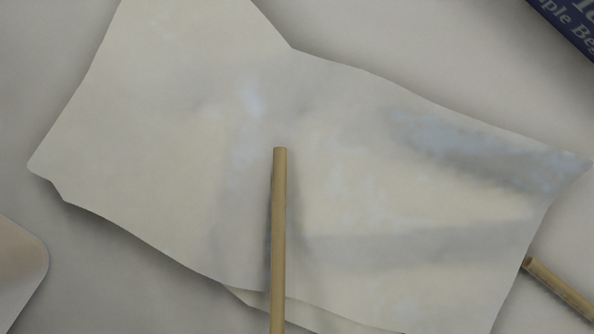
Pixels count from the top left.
1. The thin wooden stick located at (280, 239) is how far from the camera? Answer in a sentence.
The range from the camera to the thin wooden stick located at (280, 239) is 16.6 centimeters.
2. From where this photo was taken, how far away is point (280, 112)? Answer in a sentence.
The range from the camera to point (280, 112) is 17.5 centimeters.
3. What's the distance to point (214, 143) from the camera position? Answer in a sentence.
Point (214, 143) sits 16.7 centimeters from the camera.
4. Are the camera and point (292, 171) separated by more than 10 centimeters?
yes
5. how far apart point (214, 143) and the thin wooden stick located at (280, 239)
Answer in a sentence.
Taking depth into account, point (214, 143) and the thin wooden stick located at (280, 239) are 4.1 centimeters apart.
6. Camera distance of point (393, 213)? Answer in a sentence.
Point (393, 213) has a depth from the camera of 17.5 centimeters.
7. What is the distance between point (280, 112) and point (342, 144), measured point to point? Answer in a sentence.
Point (342, 144) lies at a distance from point (280, 112) of about 2.6 centimeters.
